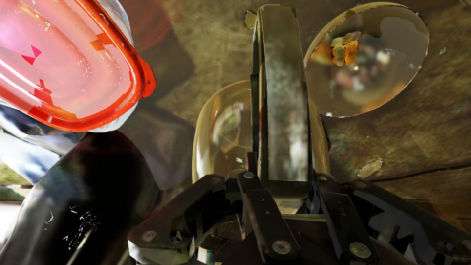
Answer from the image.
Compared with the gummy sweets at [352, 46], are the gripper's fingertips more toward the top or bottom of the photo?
bottom
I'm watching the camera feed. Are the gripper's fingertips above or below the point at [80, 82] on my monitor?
below
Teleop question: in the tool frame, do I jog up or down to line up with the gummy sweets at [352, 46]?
up
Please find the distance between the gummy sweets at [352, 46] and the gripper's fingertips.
approximately 18.8 cm
